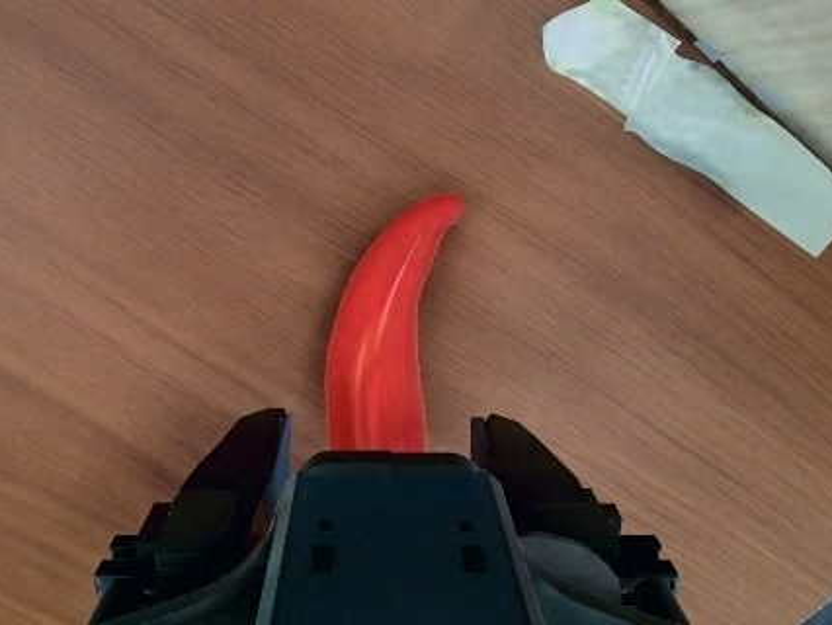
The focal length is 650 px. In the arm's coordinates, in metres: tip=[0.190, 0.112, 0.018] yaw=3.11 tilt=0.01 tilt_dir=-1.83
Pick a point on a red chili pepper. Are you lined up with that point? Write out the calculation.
Red chili pepper: at (387, 288)
Going straight down, the gripper lands at: (380, 411)
Error right in the image ≈ 0.002 m
Error up in the image ≈ 0.032 m
Image right, in the arm's axes = (cos(yaw), sin(yaw)) = (cos(3.11), sin(3.11)) = (-1.000, 0.032)
Image up, in the arm's axes = (-sin(yaw), cos(yaw)) = (-0.032, -1.000)
Move = error right × image right + error up × image up = 0.002 × (-1.000, 0.032) + 0.032 × (-0.032, -1.000) = (-0.003, -0.032) m
Target = tip + move = (0.190, 0.112) + (-0.003, -0.032) = (0.187, 0.080) m
Distance to move = √((-0.003)² + (-0.032)²) = 0.032 m
Lined up (within 0.02 m)? 0.032 ≥ 0.02, so no
